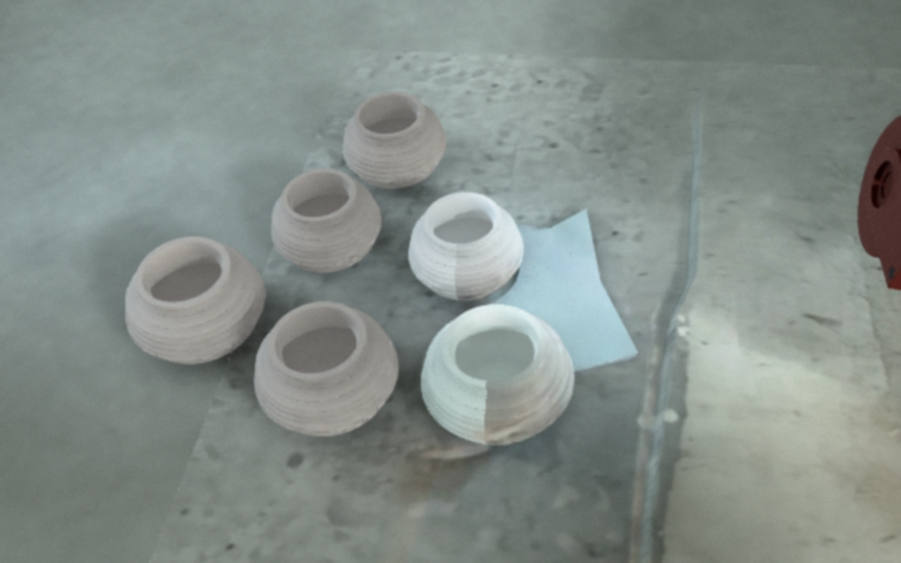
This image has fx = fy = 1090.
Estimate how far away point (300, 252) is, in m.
0.98
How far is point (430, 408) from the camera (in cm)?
85.6
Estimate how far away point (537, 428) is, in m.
0.83
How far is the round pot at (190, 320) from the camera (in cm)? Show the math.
Actual size ≈ 11.1 cm
Edges: (164, 360), (223, 243)
Apparent size = √((223 − 164)² + (360 − 243)²) = 131 px
Distance from the camera = focal length × actual size / apparent size = 1090 × 11.1 / 131 = 92.4 cm
